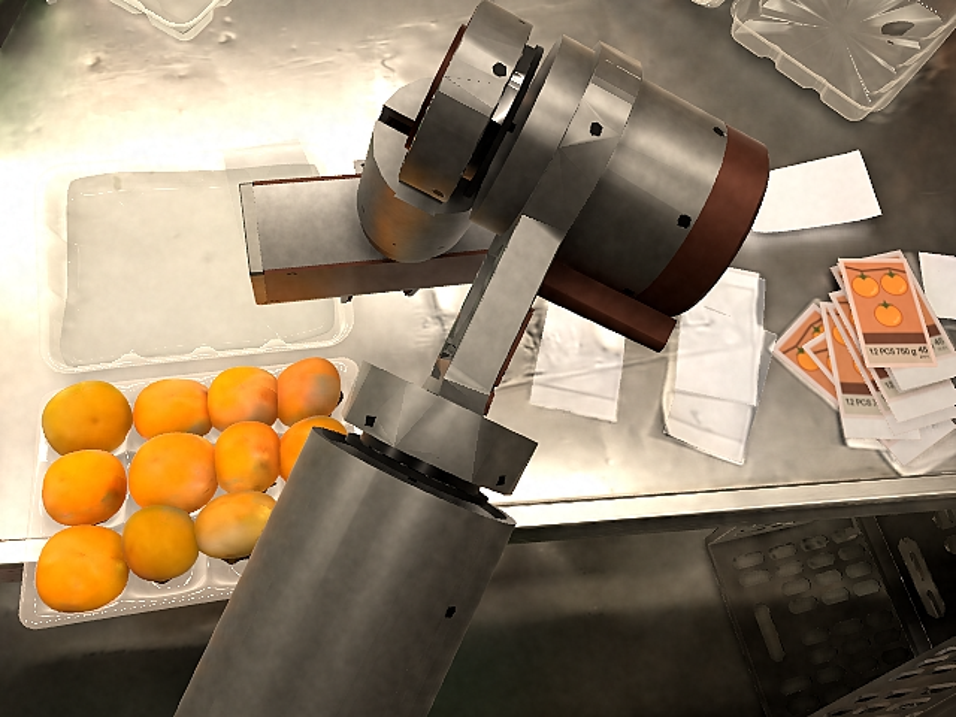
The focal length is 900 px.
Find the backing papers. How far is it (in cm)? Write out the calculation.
Position in the image: (702, 351)
Edges: (679, 330), (761, 338)
Size in pixels = √((761 - 679)² + (338 - 330)²) = 82 px
True size ≈ 6.6 cm
Depth = focal length × true size / size in pixels = 900 × 6.6 / 82 = 72.4 cm
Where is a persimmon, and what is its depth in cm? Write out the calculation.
Position in the image: (244, 442)
Edges: (247, 421), (247, 489)
Size in pixels = 489 - 421 = 68 px
True size ≈ 4.5 cm
Depth = focal length × true size / size in pixels = 900 × 4.5 / 68 = 59.6 cm
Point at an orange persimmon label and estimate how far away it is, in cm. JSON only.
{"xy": [870, 290], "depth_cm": 73.1}
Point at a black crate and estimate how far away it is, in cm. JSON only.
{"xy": [899, 592], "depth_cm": 99.9}
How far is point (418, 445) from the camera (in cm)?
26.2
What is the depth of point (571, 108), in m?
0.265
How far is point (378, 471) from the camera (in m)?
0.257
